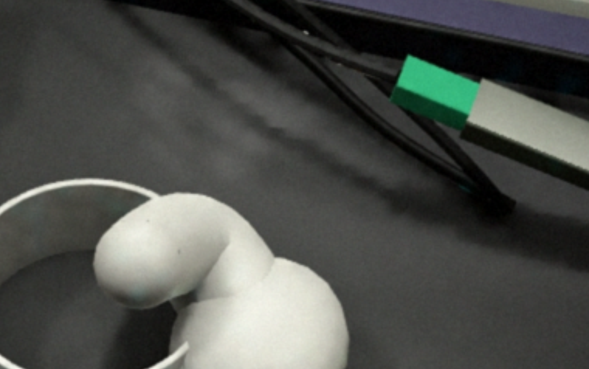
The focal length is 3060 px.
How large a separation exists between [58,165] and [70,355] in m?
0.073

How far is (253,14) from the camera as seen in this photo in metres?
0.922

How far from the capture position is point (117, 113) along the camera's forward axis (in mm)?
966

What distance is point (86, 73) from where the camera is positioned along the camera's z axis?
97.6 centimetres

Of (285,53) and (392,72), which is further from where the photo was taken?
(285,53)

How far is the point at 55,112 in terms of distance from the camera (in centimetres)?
96.6

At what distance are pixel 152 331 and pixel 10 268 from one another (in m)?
0.048

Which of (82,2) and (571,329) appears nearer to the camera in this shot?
(571,329)

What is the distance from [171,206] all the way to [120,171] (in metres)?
0.082

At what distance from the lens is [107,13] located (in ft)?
3.257

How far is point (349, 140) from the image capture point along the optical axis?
3.157 ft

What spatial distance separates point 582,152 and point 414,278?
6.9 cm

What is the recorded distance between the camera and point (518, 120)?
0.899 metres

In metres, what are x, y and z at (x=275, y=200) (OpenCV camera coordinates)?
(-0.006, 0.005, 0.946)

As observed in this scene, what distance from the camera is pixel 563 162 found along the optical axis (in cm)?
89.4

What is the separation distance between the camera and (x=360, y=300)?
0.924 meters

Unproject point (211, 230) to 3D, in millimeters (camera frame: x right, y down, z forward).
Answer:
(-24, 13, 878)

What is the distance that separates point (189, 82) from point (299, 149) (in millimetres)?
44

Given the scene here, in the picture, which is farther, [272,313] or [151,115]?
[151,115]

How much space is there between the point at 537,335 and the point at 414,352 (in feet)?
0.123

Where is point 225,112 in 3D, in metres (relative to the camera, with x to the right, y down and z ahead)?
(-0.022, -0.023, 0.968)
